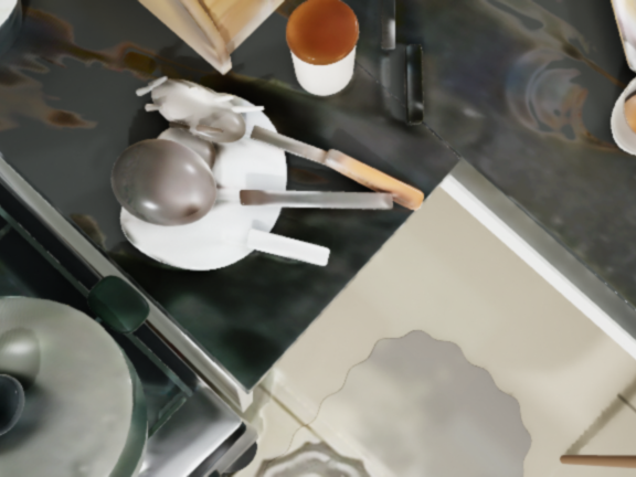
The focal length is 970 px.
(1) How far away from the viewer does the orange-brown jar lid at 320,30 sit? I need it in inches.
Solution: ~36 inches
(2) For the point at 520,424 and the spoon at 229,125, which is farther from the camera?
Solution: the point at 520,424
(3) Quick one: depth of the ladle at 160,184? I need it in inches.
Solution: ~36 inches
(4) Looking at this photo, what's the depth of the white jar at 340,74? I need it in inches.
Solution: ~38 inches
